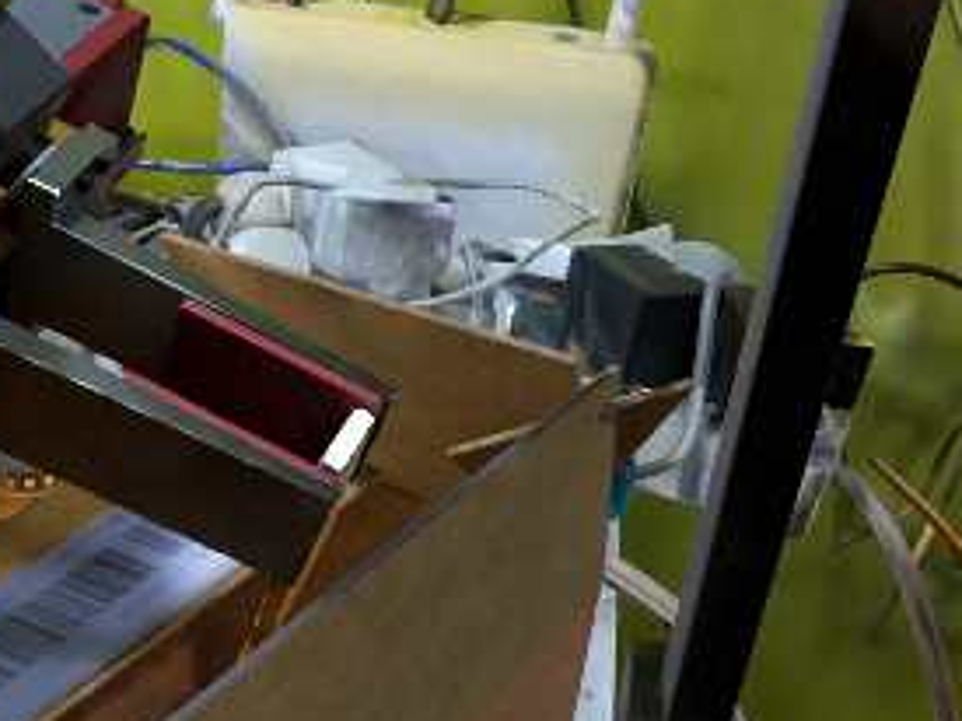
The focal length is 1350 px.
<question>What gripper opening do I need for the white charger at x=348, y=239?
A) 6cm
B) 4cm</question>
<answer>B</answer>
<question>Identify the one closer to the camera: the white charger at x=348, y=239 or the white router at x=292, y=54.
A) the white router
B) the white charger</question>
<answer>B</answer>
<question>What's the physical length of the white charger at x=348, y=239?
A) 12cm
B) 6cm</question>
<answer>B</answer>
